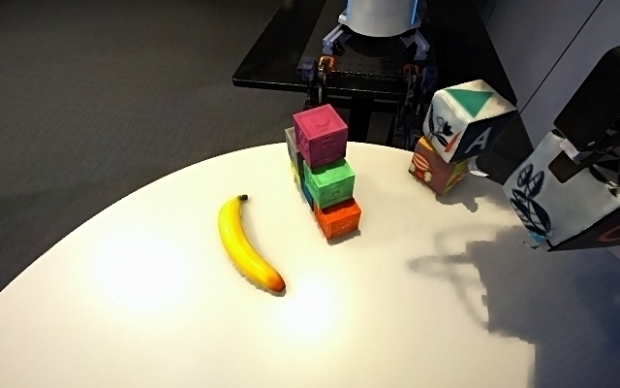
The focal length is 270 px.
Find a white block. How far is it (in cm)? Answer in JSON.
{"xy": [477, 128], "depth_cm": 35.1}
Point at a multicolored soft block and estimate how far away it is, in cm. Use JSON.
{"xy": [444, 177], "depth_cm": 43.3}
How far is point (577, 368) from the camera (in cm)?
31.7
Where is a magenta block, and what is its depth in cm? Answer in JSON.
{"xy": [328, 140], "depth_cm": 34.3}
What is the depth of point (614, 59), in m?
0.153
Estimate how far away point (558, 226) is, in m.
0.229
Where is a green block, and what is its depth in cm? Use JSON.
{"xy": [325, 189], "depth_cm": 36.4}
